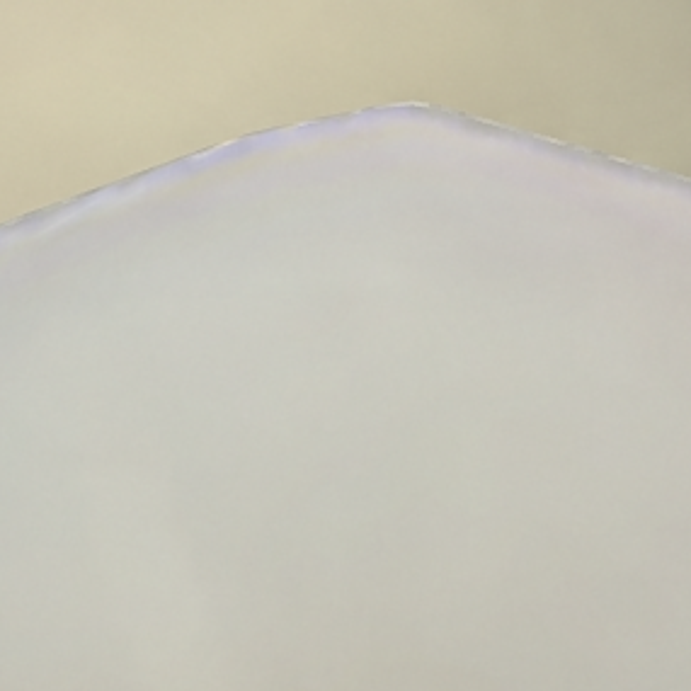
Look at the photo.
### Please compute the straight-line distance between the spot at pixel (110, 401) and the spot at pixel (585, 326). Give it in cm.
2.0

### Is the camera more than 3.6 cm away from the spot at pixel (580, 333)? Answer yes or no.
yes

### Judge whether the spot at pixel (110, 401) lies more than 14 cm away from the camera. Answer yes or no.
no

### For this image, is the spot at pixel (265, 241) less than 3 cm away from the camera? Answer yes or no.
no

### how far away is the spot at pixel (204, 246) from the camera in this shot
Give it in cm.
6.2

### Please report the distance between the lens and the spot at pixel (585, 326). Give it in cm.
6.1

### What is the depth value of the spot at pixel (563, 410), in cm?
6.0

